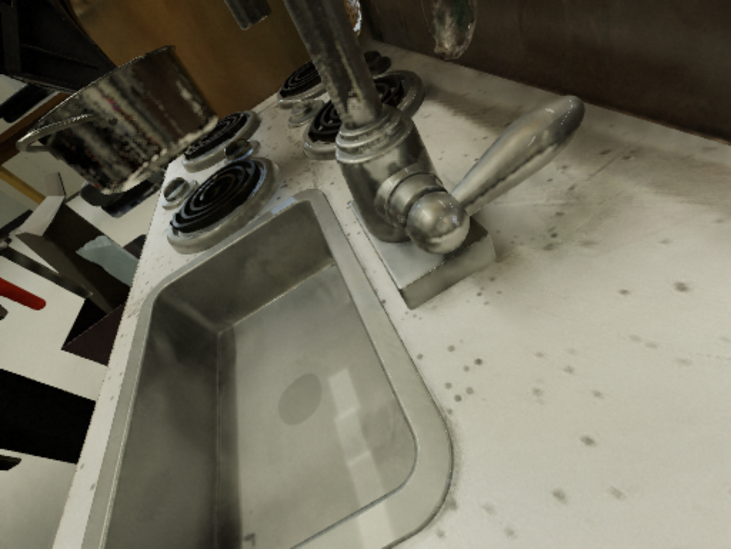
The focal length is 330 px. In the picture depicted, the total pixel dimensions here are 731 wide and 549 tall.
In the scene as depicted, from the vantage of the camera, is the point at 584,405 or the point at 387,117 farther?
the point at 387,117

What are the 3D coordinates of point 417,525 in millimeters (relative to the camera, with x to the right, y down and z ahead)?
(17, 83, 111)

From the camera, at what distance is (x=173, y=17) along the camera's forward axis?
1.491ft

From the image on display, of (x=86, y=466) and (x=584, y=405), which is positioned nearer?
(x=584, y=405)

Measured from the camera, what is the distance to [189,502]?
205 millimetres

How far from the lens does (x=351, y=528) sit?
4.66 inches

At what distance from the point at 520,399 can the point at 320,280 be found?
220 mm

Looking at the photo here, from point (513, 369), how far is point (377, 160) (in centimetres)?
10.1

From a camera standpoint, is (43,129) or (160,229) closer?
(43,129)

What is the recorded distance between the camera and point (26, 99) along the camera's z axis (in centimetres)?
80.7

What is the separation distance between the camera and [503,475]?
0.365 feet

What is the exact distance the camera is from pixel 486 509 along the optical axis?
0.353 feet

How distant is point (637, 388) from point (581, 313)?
31mm

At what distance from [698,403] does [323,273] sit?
0.264 meters

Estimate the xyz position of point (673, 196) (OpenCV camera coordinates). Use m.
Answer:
(0.135, -0.034, 0.146)

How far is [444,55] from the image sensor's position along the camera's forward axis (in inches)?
7.49

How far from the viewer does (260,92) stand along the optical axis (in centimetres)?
54.0

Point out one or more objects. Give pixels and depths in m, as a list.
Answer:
- silver pot [114,142]: 0.231 m
- hanging utensil [451,13]: 0.182 m
- cardboard box [52,219]: 0.826 m
- hob knob [172,190]: 0.417 m
- packing paper [122,258]: 0.985 m
- tap spout [321,29]: 0.115 m
